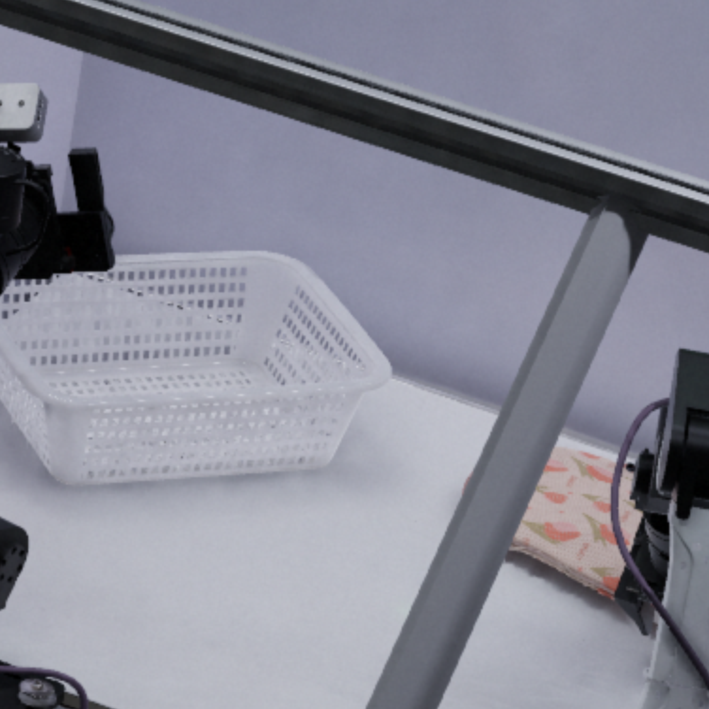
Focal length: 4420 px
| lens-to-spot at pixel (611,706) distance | 3.8 meters. |
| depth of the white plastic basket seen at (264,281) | 4.2 meters. |
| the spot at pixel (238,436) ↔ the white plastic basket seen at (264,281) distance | 0.2 meters. |
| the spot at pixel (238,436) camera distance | 4.1 meters. |
